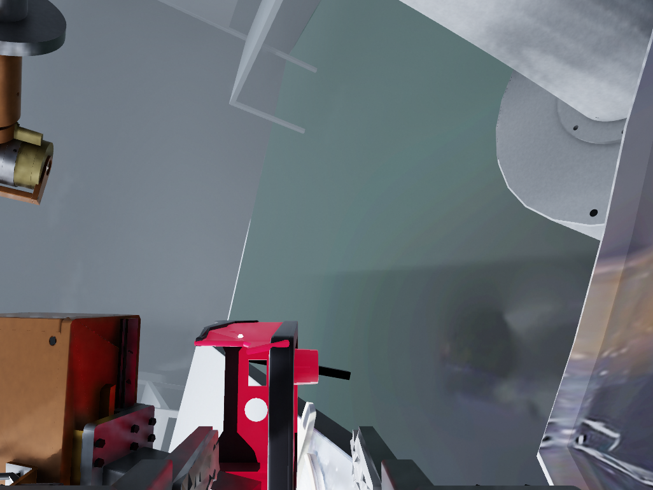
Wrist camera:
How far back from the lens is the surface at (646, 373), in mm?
approximately 286 mm
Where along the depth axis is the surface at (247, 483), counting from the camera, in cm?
approximately 17.0 cm
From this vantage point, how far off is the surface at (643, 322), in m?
approximately 0.283 m
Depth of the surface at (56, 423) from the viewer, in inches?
approximately 6.8 in
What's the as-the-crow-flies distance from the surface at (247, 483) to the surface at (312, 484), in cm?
approximately 38.6 cm
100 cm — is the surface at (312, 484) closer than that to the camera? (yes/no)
yes
